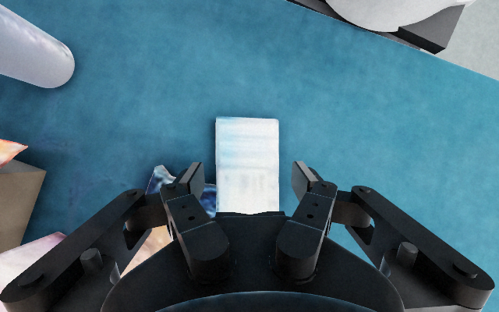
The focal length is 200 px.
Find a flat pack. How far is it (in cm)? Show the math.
Location: (255, 140)
Edge pixels: (216, 165), (278, 165)
Apparent span = 278 - 216 = 62 px
Actual span ≈ 5.4 cm
Depth = focal length × actual span / apparent span = 200 × 5.4 / 62 = 17.4 cm
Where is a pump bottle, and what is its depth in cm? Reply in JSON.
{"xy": [24, 52], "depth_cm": 14.1}
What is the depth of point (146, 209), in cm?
10.0
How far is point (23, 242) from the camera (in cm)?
18.0
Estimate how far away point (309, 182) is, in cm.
11.5
